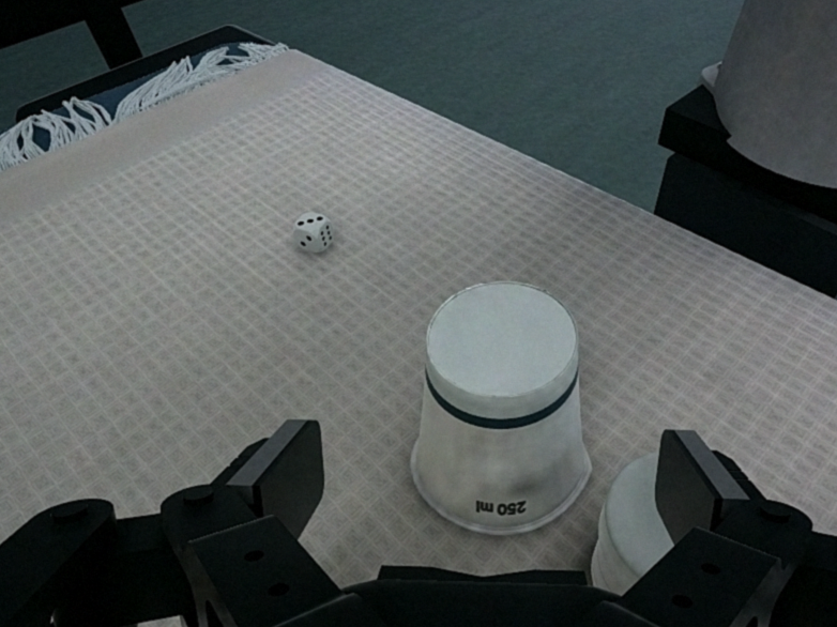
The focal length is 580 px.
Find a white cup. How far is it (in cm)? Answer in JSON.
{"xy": [495, 370], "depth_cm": 18.5}
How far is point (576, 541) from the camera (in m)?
0.238
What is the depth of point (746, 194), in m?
0.382
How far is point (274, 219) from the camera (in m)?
0.363
